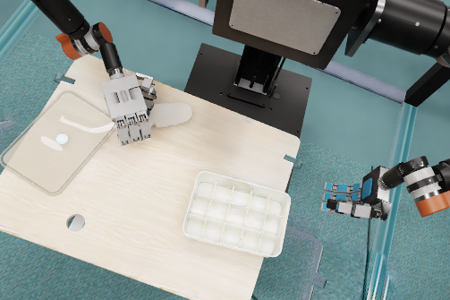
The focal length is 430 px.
Give your best guess for how wide the clear box lid is. (in meters) Roughly is fine. Use a full sentence.
The real width of the clear box lid is roughly 0.2 m.
What's the biggest dimension of the cream divided box @ column 212, row 217? (in meters) Roughly is fine. Use a full sentence.
Based on the photo, the length of the cream divided box @ column 212, row 217 is estimated at 0.3 m.
How wide should I open the fingers to get around the cream divided box @ column 212, row 217? (in meters) Roughly is fine. Use a full sentence.
To fit around the cream divided box @ column 212, row 217, the fingers should spread 0.2 m.
If I drew a straight line from the beige rounded slab @ column 165, row 120 to the cream divided box @ column 212, row 217, how long would it be? (in meters) Roughly is fine. Use a full sentence.
The estimated distance from the cream divided box @ column 212, row 217 to the beige rounded slab @ column 165, row 120 is 0.3 m.
how long is the thing, the clear box lid
(in meters) Roughly is fine. Use a full sentence.
The overall length of the clear box lid works out to 0.3 m.
Say the depth of the cream divided box @ column 212, row 217. (in meters) Roughly is fine. Use a full sentence.
The depth of the cream divided box @ column 212, row 217 is 1.3 m.
